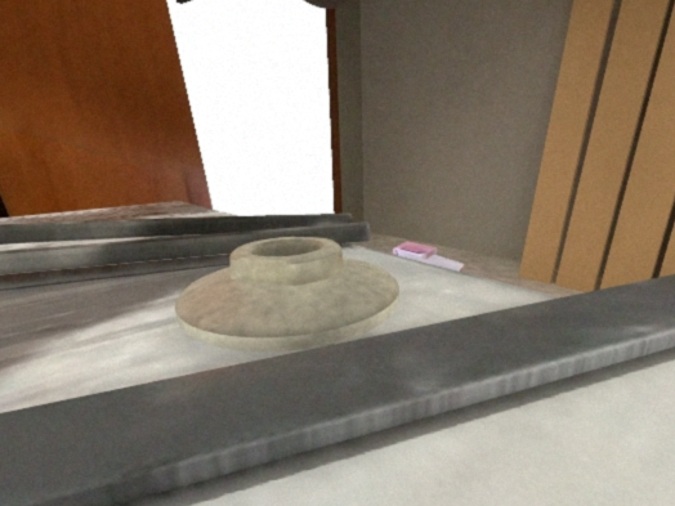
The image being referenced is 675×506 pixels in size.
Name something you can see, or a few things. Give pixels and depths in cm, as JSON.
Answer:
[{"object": "beige-grey flange washer", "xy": [271, 278], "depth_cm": 7.3}]

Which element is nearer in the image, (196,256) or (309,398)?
(309,398)

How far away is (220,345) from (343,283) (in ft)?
0.090

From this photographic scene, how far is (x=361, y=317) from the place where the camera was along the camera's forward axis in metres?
0.066

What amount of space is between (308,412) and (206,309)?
0.036 metres

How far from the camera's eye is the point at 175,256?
0.124 meters

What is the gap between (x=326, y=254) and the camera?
0.076 metres

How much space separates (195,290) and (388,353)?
0.048 meters

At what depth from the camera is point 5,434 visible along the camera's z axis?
0.124ft

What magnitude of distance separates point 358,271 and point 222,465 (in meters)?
0.054

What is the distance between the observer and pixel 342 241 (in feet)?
0.463

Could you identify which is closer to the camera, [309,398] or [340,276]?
[309,398]

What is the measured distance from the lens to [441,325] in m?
0.063

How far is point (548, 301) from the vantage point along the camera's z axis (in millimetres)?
71

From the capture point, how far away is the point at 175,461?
0.034 meters

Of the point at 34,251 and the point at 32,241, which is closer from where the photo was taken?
the point at 34,251

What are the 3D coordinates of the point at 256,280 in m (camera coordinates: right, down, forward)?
(-0.017, 0.006, 0.074)

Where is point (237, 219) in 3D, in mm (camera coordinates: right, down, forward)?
(-45, -14, 156)
